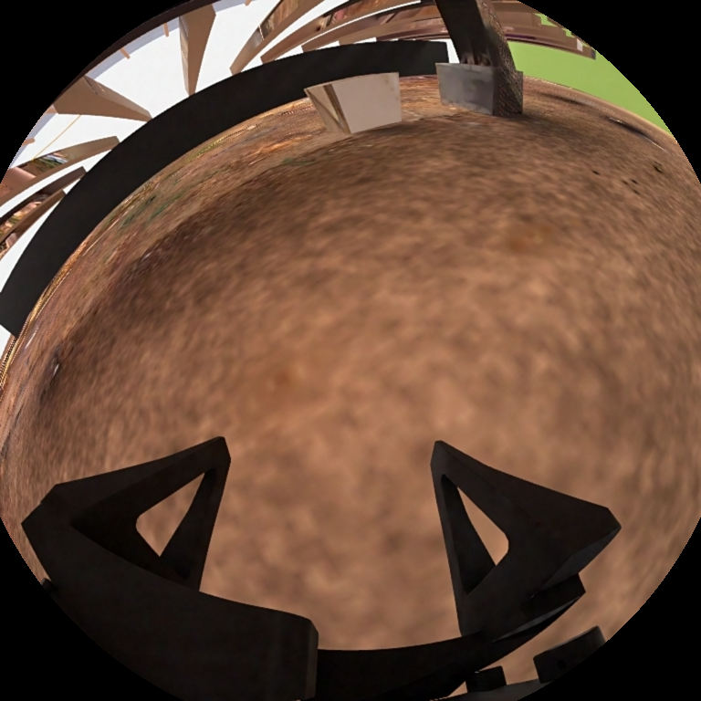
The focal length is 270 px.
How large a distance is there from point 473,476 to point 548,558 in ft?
0.121

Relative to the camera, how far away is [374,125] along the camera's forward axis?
659 mm

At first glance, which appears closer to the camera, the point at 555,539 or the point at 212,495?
the point at 555,539

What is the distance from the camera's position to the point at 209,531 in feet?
0.255

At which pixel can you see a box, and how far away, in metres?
(352, 95), 0.538 metres

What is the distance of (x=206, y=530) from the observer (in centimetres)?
7.6

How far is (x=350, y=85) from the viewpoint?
505 mm

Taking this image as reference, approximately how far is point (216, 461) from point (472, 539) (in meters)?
0.102

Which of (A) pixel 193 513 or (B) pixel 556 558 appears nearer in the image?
(B) pixel 556 558

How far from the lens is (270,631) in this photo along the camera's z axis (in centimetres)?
2.0

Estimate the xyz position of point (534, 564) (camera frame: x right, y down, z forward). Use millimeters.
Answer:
(38, 44, 33)

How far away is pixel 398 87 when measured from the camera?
21.63 inches

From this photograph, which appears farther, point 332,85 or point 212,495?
point 332,85

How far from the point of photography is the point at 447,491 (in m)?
0.087

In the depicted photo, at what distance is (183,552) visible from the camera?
0.210ft

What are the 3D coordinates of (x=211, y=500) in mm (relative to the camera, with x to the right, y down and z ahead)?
(-55, 59, 84)

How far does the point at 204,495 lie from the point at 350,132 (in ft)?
3.112
